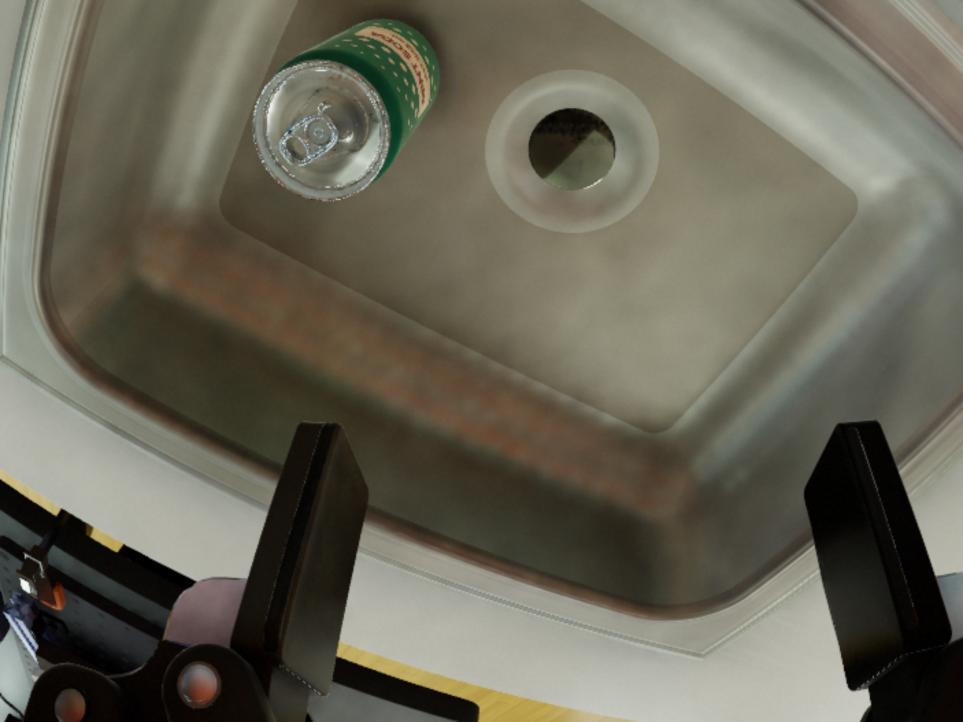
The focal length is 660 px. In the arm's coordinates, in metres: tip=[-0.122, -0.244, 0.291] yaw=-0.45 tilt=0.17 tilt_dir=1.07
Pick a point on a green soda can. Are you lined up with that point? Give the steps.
Green soda can: pixel (354, 77)
Going straight down, the gripper lands at: (566, 81)
Offset right in the picture ≈ -0.076 m
Offset up in the picture ≈ 0.026 m
Picture right, in the arm's axes = (cos(yaw), sin(yaw)) = (cos(-0.45), sin(-0.45)) = (0.900, -0.435)
Picture up, in the arm's axes = (-sin(yaw), cos(yaw)) = (0.435, 0.900)
Move = offset right × picture right + offset up × picture up = -0.076 × (0.900, -0.435) + 0.026 × (0.435, 0.900) = (-0.057, 0.056) m
Goal = tip + move = (-0.122, -0.244) + (-0.057, 0.056) = (-0.179, -0.188) m
Length of the move = √((-0.057)² + 0.056²) = 0.080 m
Lined up (within 0.02 m)? 0.080 ≥ 0.02, so no
